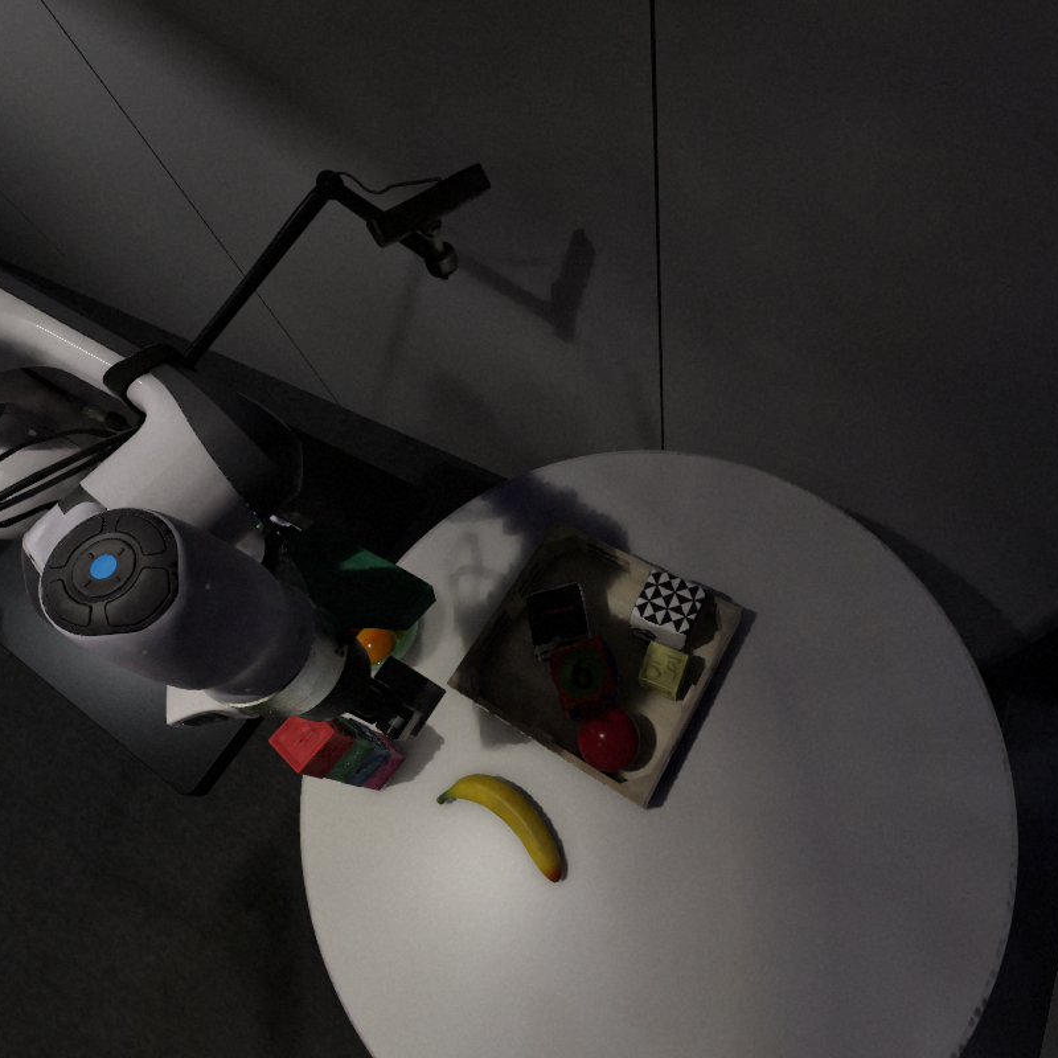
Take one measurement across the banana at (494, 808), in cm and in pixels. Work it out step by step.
Actual span ~ 15.5 cm
Endpoints: (455, 781), (558, 852)
Apparent span = sqrt((558 - 455)**2 + (852 - 781)**2) = 125 px
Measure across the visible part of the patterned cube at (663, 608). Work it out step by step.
Actual span ~ 8.7 cm
Endpoints: (637, 597), (698, 624)
Apparent span = sqrt((698 - 637)**2 + (624 - 597)**2) = 67 px
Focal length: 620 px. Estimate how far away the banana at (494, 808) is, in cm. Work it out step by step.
Distance = focal length * actual span / apparent span = 620 * 15.5 / 125 = 76.9 cm
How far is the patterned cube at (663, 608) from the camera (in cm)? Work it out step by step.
Distance = focal length * actual span / apparent span = 620 * 8.7 / 67 = 80.5 cm
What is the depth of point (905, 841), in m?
0.72
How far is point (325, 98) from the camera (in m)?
1.19
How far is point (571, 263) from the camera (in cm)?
122.0
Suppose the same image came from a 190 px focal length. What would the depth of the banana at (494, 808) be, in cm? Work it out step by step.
Distance = focal length * actual span / apparent span = 190 * 15.5 / 125 = 23.6 cm
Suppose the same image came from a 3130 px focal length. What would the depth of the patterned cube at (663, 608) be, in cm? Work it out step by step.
Distance = focal length * actual span / apparent span = 3130 * 8.7 / 67 = 406.4 cm
